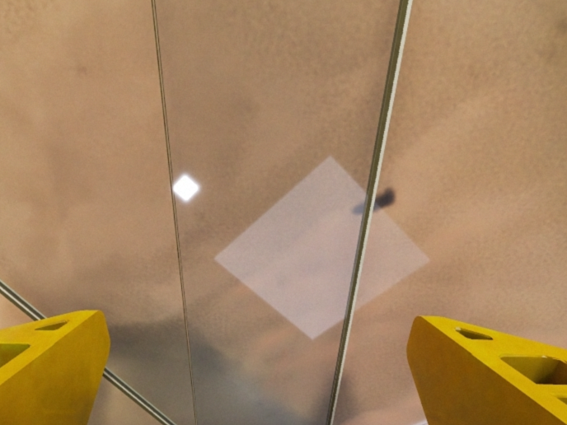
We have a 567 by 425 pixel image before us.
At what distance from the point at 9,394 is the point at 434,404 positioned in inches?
3.37

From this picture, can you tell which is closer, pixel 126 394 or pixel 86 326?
pixel 86 326

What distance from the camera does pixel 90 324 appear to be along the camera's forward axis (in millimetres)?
81

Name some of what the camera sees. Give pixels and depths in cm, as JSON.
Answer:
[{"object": "clear glass strip", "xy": [312, 85], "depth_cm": 8.5}]

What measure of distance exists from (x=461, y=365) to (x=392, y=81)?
0.061 m

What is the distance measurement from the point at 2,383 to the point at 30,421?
0.012m

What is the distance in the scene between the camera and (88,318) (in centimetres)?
8.0

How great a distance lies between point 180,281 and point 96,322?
0.089ft

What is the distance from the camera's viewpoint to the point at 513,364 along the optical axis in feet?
0.245

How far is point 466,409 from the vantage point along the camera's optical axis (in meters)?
0.074

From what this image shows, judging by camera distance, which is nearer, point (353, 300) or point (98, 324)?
point (98, 324)

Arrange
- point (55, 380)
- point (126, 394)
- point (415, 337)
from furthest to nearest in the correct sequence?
1. point (126, 394)
2. point (415, 337)
3. point (55, 380)

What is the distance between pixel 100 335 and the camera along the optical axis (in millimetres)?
87

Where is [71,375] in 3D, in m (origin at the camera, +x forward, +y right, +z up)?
(0.073, -0.047, -0.036)

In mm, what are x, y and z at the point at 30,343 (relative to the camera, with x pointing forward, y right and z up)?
(65, -51, -26)

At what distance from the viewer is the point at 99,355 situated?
0.282ft

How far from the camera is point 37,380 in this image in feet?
0.199

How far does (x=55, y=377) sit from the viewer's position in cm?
6.6
